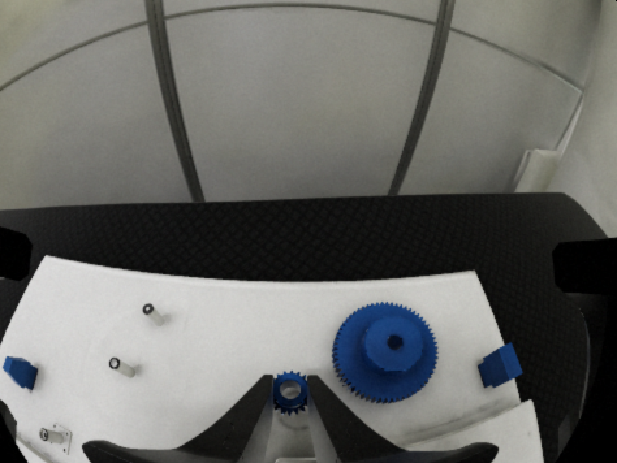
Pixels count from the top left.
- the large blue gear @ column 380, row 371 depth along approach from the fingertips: 15mm
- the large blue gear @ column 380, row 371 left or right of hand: right
